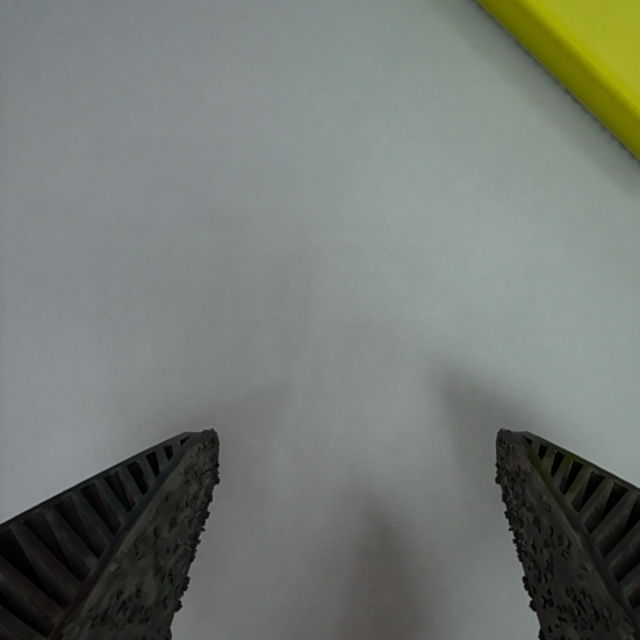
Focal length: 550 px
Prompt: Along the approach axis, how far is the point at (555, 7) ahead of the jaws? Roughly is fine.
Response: About 0.07 m along the axis.

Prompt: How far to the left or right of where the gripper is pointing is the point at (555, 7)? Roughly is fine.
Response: It's 0.04 m right.

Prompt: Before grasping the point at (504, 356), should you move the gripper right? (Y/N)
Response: Y

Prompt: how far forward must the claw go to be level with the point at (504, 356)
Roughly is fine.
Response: I'd say 0.05 m.

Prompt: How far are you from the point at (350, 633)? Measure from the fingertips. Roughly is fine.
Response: Distance is 0.09 m.

